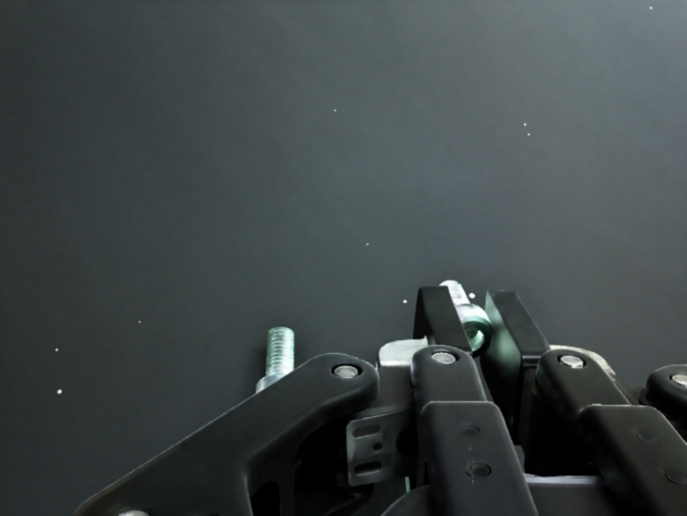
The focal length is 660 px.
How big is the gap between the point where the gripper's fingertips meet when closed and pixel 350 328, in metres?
0.037

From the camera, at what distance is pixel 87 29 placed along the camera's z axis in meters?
0.259

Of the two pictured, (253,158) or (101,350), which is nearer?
(101,350)

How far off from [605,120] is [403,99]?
72 mm

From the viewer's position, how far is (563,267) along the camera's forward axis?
0.205 metres

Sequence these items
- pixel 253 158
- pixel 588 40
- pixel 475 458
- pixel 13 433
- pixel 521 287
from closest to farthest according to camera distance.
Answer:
pixel 475 458 → pixel 13 433 → pixel 521 287 → pixel 253 158 → pixel 588 40

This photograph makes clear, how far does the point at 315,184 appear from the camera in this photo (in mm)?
221

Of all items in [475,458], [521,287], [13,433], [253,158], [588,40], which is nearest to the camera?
[475,458]

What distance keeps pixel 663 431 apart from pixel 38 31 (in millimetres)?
258

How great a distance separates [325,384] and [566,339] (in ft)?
0.342

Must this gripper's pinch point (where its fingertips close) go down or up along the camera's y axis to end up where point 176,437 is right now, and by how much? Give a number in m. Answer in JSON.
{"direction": "down", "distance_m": 0.031}

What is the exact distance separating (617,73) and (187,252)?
6.79 inches

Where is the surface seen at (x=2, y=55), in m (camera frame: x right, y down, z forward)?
(-0.130, -0.077, 0.251)

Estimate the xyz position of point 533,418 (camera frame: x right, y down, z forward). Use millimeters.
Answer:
(36, 31, 126)

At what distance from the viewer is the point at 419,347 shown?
13.9cm

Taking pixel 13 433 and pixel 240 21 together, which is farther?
pixel 240 21

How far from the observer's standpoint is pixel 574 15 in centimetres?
26.7

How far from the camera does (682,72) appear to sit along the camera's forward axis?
0.822 feet

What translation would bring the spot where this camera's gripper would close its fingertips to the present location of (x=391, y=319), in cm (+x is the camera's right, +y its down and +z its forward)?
(-1.6, 0.1, 2.4)

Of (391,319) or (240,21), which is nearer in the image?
(391,319)

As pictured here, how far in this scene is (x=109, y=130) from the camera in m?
0.232

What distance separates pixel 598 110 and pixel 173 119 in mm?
153

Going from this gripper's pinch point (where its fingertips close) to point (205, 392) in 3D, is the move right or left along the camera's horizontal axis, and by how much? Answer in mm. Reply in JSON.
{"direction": "left", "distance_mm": 69}

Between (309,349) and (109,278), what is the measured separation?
0.216 ft

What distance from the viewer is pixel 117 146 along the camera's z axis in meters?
0.228

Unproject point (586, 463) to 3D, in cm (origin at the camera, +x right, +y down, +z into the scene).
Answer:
(3.7, 3.1, 9.9)

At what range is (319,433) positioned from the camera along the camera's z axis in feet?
0.389
